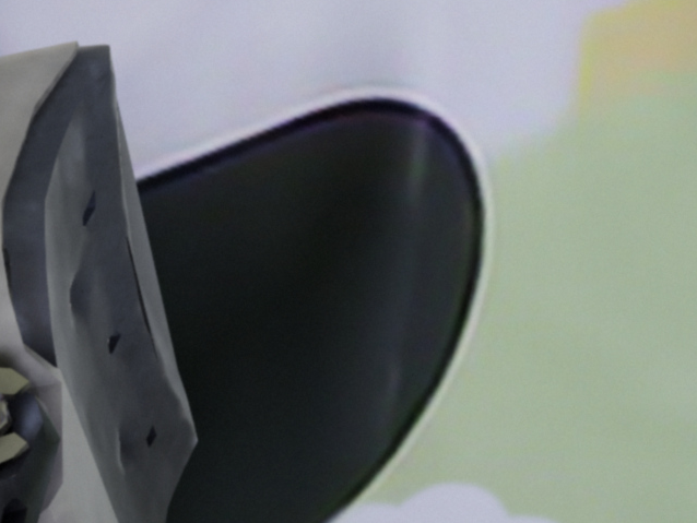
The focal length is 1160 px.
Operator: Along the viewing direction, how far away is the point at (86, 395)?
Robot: 10.7 cm
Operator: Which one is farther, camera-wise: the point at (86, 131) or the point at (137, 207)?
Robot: the point at (137, 207)
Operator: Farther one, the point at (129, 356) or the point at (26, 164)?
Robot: the point at (129, 356)
